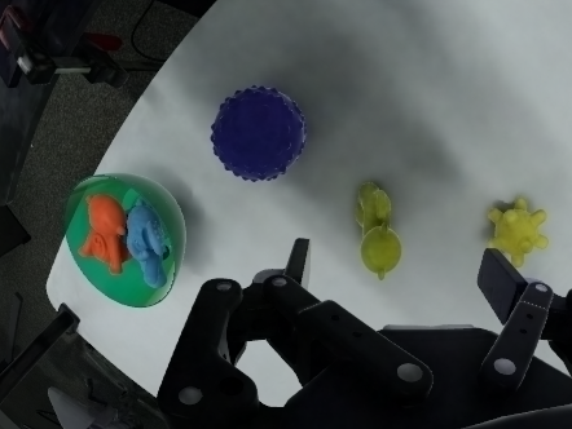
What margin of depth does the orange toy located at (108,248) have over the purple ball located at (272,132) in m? ~0.083 meters.
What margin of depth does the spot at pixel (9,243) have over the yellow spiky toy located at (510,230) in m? ~0.931 meters.
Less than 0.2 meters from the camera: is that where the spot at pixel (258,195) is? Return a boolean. False
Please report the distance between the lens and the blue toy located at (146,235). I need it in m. ~0.298 meters.
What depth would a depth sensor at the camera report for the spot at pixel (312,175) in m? ~0.344 meters.
